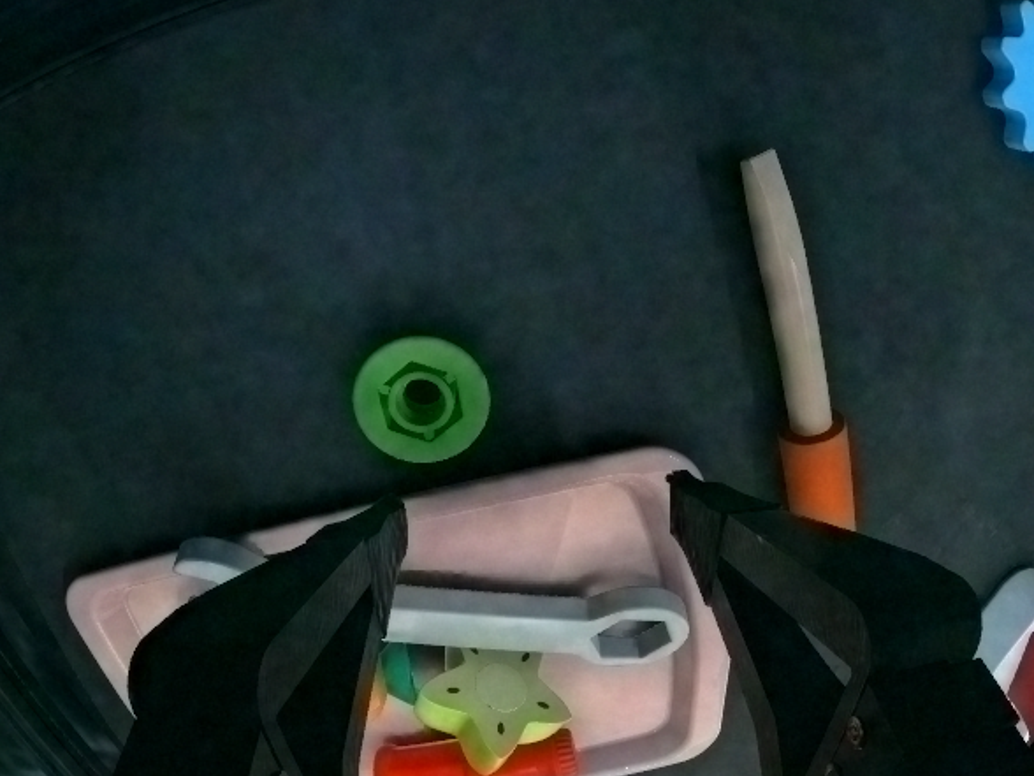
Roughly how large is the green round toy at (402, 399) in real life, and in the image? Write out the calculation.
Actual size ~ 3.5 cm
Opposite edges: (351, 399), (490, 399)
Size in pixels = 490 - 351 = 139 px
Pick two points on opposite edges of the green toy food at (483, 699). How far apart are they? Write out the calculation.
Actual size ~ 4.0 cm
Opposite edges: (437, 730), (541, 662)
Size in pixels = sqrt((541 - 437)**2 + (730 - 662)**2) = 124 px
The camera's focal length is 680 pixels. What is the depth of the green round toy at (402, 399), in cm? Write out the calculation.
Distance from the camera = focal length * actual size / size in pixels = 680 * 3.5 / 139 = 17.1 cm
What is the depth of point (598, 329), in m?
0.174
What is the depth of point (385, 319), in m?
0.167
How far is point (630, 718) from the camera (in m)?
0.250
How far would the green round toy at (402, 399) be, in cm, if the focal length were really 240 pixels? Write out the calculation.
Distance from the camera = focal length * actual size / size in pixels = 240 * 3.5 / 139 = 6.0 cm
